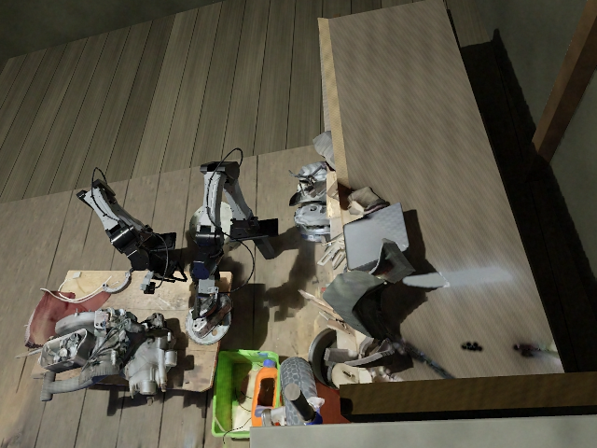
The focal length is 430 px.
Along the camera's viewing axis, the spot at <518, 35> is 1.9 meters out.
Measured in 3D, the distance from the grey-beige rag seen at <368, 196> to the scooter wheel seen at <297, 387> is 0.7 meters.
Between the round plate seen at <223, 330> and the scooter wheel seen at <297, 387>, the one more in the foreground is the scooter wheel.
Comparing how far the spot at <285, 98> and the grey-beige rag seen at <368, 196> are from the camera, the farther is the spot at <285, 98>.
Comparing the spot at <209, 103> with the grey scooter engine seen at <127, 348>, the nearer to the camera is the grey scooter engine seen at <127, 348>.
